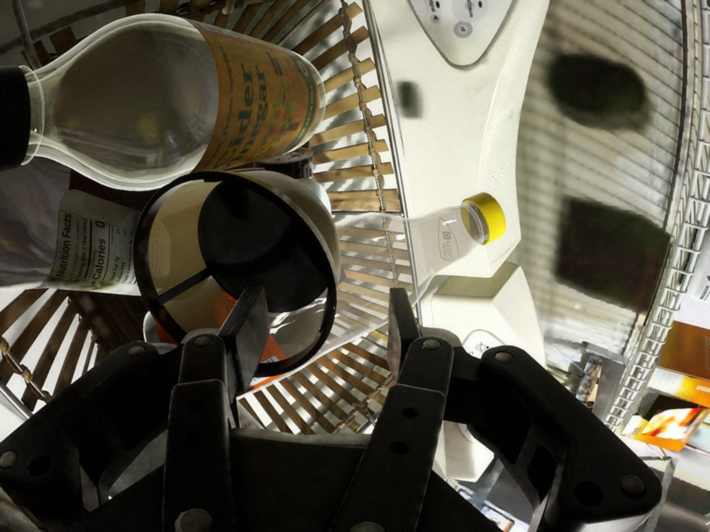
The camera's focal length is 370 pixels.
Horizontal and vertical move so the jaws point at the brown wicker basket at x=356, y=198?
right 12 millimeters, up 15 millimeters

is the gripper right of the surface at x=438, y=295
no

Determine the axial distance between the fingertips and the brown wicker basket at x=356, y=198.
132 millimeters

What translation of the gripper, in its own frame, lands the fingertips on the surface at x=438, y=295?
right 125 millimeters, down 155 millimeters, forward 318 millimeters

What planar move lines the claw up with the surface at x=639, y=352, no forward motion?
right 341 millimeters, down 149 millimeters

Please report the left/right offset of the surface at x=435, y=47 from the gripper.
right 87 millimeters

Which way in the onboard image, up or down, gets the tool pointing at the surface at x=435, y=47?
up

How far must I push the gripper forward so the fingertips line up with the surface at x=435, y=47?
230 millimeters

